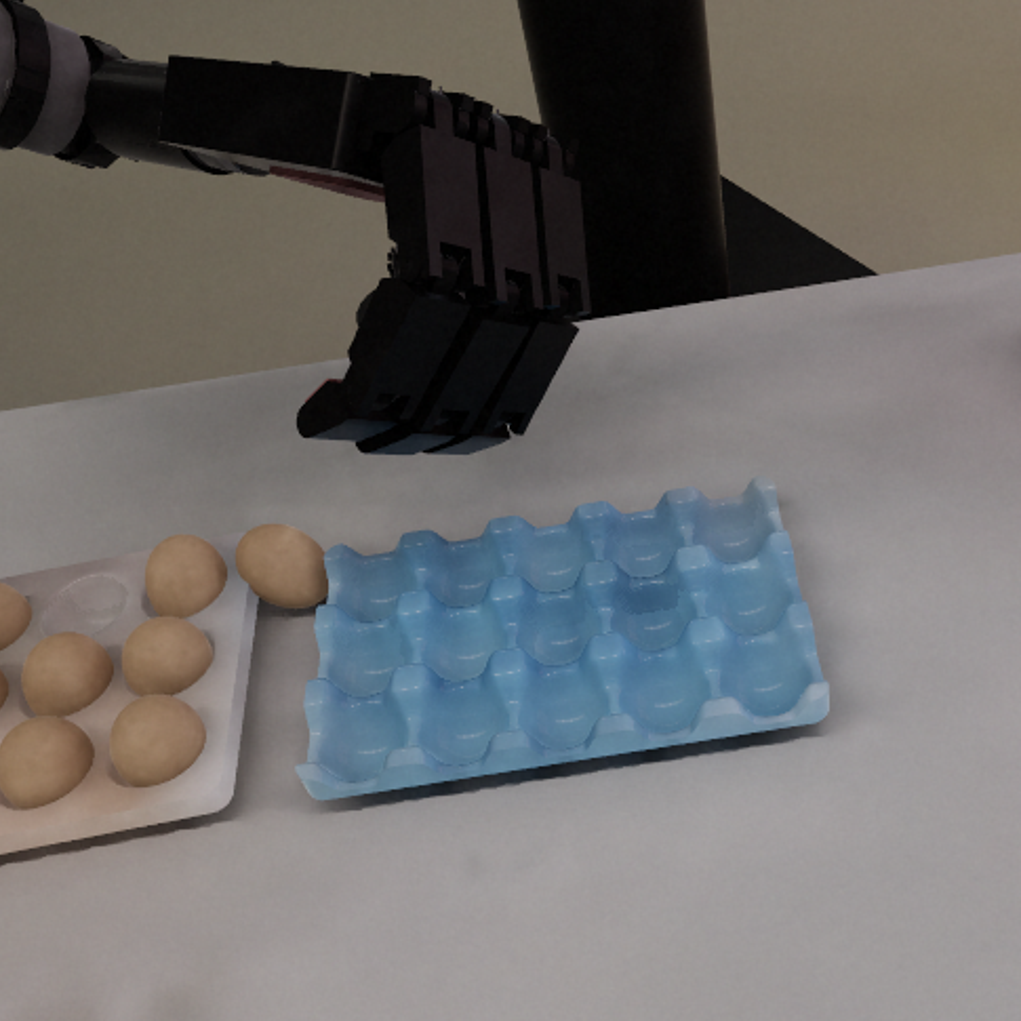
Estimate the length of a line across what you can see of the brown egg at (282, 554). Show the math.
Real size: about 4.3 cm
Edges: (282, 524), (282, 605)
Size in pixels = 605 - 524 = 81 px
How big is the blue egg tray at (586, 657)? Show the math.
Real size: about 24.0 cm
Edges: (317, 673), (801, 597)
Size in pixels = sqrt((801 - 317)^2 + (673 - 597)^2) = 490 px
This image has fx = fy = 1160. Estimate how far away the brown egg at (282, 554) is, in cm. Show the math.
Distance = focal length * real size / size in pixels = 1160 * 4.3 / 81 = 61.6 cm
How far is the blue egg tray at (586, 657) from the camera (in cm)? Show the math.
Distance = focal length * real size / size in pixels = 1160 * 24.0 / 490 = 56.8 cm
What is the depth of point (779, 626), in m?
0.54
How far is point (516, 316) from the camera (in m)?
0.48
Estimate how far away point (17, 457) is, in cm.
75.9
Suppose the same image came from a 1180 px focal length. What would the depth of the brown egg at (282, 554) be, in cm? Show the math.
Distance = focal length * real size / size in pixels = 1180 * 4.3 / 81 = 62.6 cm
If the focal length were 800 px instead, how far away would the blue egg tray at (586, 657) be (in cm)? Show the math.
Distance = focal length * real size / size in pixels = 800 * 24.0 / 490 = 39.2 cm
